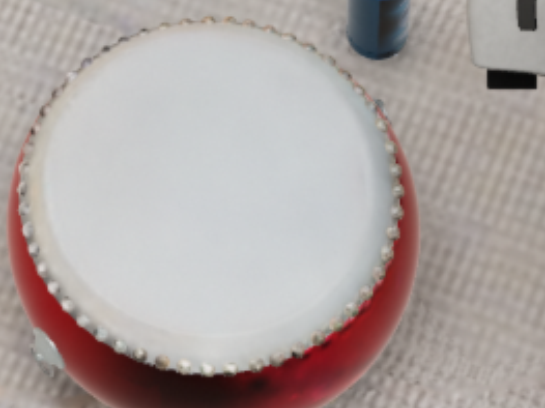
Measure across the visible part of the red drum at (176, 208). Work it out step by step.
Physical size ≈ 23.7 cm
Edges: (28, 134), (400, 320)
Size in pixels = sqrt((400 - 28)^2 + (320 - 134)^2) = 416 px
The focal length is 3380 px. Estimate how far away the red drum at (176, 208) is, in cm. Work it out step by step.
Distance from the camera = focal length * physical size / size in pixels = 3380 * 23.7 / 416 = 192.6 cm
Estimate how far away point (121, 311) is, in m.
1.884
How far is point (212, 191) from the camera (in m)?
1.918
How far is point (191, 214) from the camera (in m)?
1.912
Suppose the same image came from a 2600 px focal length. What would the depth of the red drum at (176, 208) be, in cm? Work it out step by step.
Distance from the camera = focal length * physical size / size in pixels = 2600 * 23.7 / 416 = 148.1 cm
